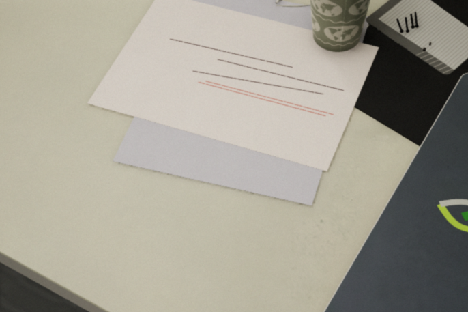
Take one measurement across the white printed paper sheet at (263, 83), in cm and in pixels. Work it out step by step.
Physical span: about 27.7 cm
Opposite edges: (125, 44), (352, 109)
Apparent span = sqrt((352 - 125)^2 + (109 - 44)^2) = 236 px
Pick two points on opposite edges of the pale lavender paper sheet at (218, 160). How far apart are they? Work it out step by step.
Physical span: about 21.5 cm
Opposite edges: (123, 139), (318, 182)
Apparent span = sqrt((318 - 123)^2 + (182 - 139)^2) = 200 px
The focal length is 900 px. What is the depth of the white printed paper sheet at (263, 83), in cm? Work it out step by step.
Depth = focal length * physical span / apparent span = 900 * 27.7 / 236 = 105.6 cm
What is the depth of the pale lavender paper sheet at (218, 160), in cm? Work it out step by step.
Depth = focal length * physical span / apparent span = 900 * 21.5 / 200 = 96.8 cm
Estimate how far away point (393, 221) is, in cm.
89.8
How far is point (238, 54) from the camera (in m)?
1.039
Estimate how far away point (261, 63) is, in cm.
103.0
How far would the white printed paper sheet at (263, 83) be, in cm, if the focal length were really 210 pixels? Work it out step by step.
Depth = focal length * physical span / apparent span = 210 * 27.7 / 236 = 24.6 cm
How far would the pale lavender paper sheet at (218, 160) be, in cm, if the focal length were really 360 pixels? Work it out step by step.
Depth = focal length * physical span / apparent span = 360 * 21.5 / 200 = 38.7 cm
